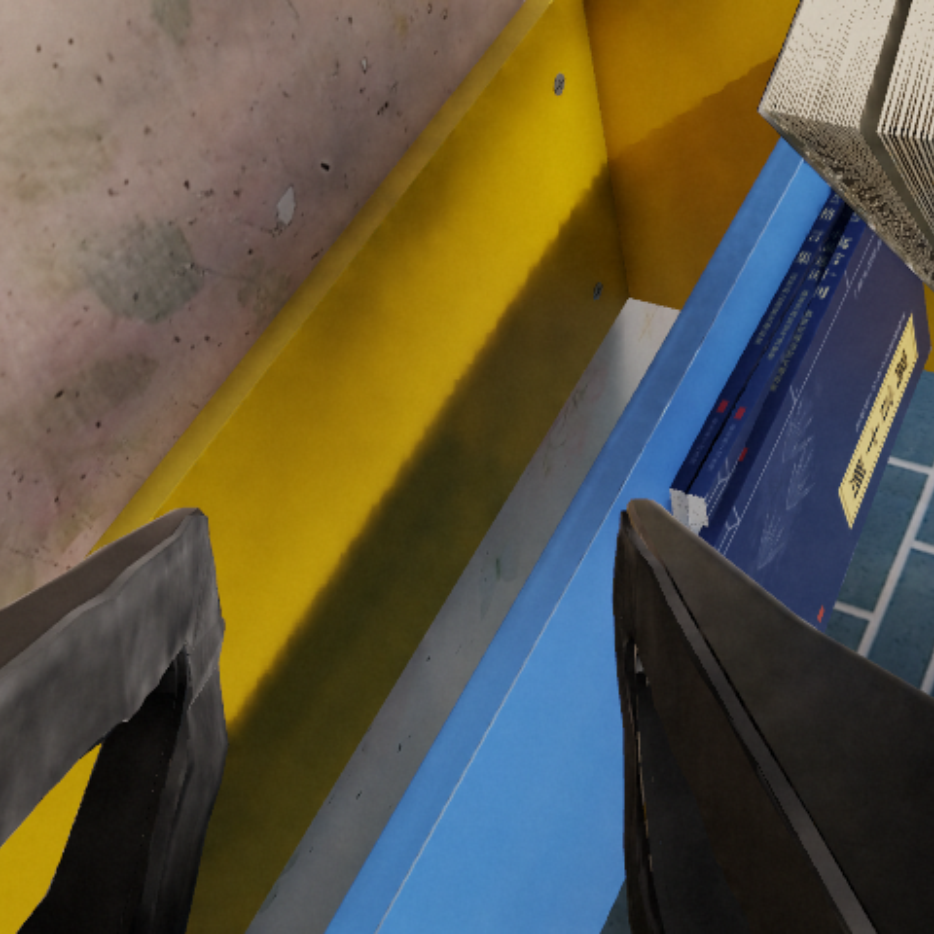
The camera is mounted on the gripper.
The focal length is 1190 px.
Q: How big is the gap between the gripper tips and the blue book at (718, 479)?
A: 28 centimetres
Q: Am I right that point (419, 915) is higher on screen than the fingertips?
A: no
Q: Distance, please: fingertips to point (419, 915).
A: 21 centimetres
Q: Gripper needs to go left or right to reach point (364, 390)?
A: left
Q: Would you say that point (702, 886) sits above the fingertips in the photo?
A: no
